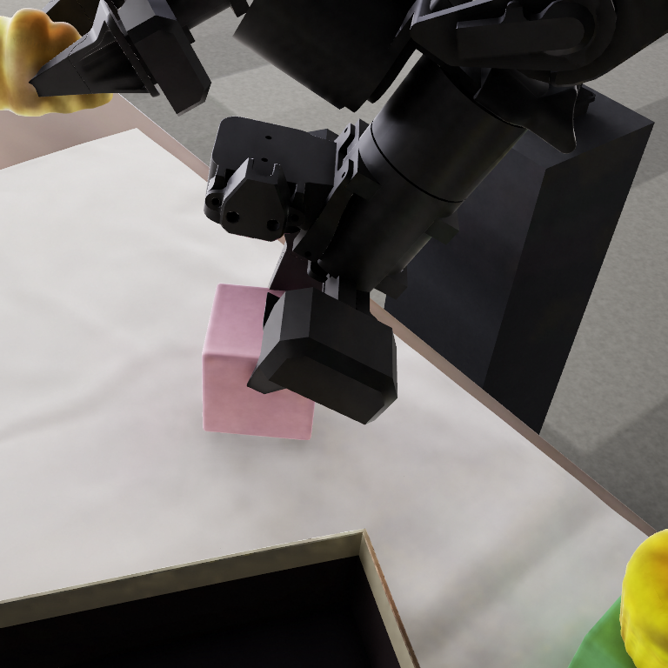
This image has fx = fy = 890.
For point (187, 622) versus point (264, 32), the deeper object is point (187, 622).
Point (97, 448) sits 526 millimetres from the camera.
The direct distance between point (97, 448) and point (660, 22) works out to 374 millimetres.
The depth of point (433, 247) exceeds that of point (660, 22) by 482 millimetres.
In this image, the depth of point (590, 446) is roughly 1586 millimetres.
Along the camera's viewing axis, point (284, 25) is 356 millimetres out.
